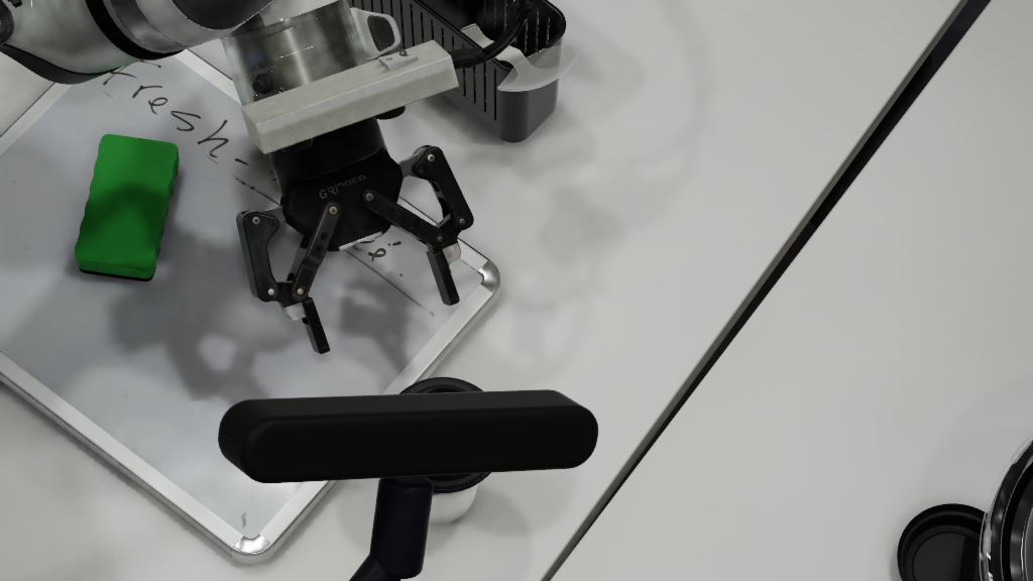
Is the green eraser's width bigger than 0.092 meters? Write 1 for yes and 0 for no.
0

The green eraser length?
0.11 meters

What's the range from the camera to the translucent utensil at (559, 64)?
1.87 meters

